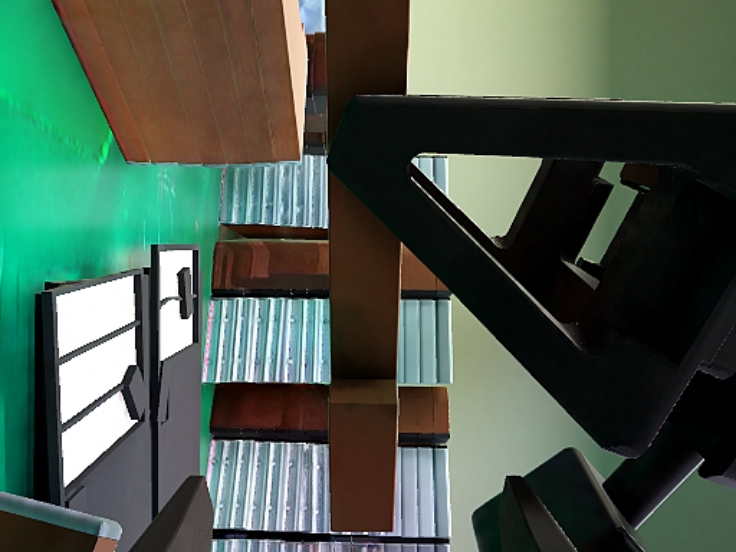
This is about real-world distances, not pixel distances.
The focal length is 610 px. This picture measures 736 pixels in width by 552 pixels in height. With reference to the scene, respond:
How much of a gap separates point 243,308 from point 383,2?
0.489 metres

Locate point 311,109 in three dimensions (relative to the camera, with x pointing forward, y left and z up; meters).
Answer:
(0.452, 0.042, 0.123)

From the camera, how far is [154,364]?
14.95 inches

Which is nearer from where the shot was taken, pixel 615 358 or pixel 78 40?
pixel 615 358

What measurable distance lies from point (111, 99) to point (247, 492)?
1.247 ft

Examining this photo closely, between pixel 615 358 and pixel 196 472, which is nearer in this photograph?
pixel 615 358

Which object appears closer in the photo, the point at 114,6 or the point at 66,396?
the point at 66,396

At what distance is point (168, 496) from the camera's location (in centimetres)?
40.5

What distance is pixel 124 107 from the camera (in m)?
0.336

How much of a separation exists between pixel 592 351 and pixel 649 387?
11 millimetres

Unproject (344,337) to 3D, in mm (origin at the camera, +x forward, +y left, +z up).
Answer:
(135, 5, -13)

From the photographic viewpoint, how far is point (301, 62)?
1.186ft

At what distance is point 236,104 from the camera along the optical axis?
13.19 inches

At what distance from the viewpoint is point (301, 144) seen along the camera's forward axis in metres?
0.368

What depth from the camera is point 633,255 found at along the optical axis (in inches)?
4.47

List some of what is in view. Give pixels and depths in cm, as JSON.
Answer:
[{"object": "wooden block", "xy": [374, 341], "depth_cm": 13.5}]

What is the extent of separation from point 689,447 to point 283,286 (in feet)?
1.481

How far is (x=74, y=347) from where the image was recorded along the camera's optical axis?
0.884 feet
